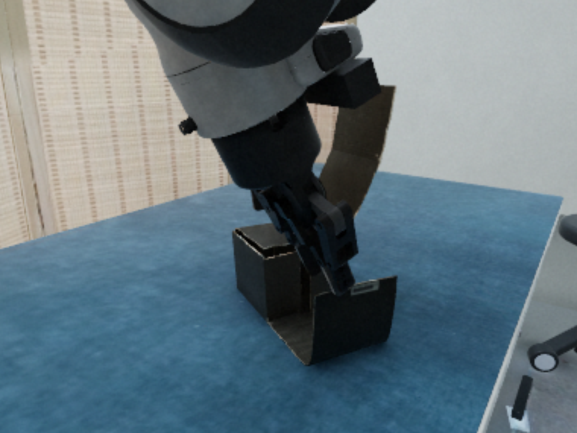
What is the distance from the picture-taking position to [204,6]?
0.479ft

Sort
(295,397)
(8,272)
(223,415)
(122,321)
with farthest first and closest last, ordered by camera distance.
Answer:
(8,272) → (122,321) → (295,397) → (223,415)

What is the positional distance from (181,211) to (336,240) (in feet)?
2.144

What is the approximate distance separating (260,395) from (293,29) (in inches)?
12.92

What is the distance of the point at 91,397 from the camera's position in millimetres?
382

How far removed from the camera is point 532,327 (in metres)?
1.842

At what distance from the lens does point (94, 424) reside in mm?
352

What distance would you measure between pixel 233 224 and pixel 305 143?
21.75 inches

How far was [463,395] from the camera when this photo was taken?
398mm

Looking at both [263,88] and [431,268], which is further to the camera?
[431,268]

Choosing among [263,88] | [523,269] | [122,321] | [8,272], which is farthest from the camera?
[523,269]

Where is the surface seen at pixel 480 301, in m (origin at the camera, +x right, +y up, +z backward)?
(0.249, -0.111, -0.568)

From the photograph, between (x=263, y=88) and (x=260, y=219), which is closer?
(x=263, y=88)

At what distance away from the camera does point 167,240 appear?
75.2cm

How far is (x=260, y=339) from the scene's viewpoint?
0.474m

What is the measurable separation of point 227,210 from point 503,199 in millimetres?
648

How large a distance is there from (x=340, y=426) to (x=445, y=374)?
131mm

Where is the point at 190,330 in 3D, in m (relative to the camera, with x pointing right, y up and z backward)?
(-0.112, -0.130, -0.488)

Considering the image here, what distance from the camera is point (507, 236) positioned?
2.637 feet

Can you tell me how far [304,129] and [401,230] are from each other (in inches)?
22.21

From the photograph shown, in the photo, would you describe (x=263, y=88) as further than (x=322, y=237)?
No

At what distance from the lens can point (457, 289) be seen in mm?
599

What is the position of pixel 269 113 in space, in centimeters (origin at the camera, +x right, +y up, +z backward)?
(-1.2, 6.6, -27.9)
